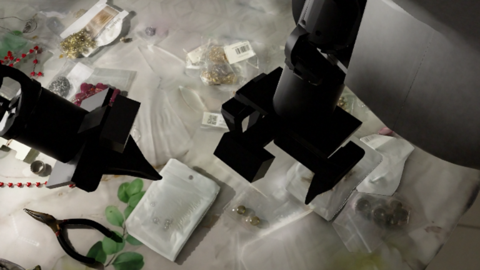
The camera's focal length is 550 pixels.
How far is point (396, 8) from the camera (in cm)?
35.3
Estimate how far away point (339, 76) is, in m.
0.46
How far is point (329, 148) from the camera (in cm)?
49.2
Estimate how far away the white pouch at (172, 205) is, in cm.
64.3
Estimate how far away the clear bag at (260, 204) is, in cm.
65.1
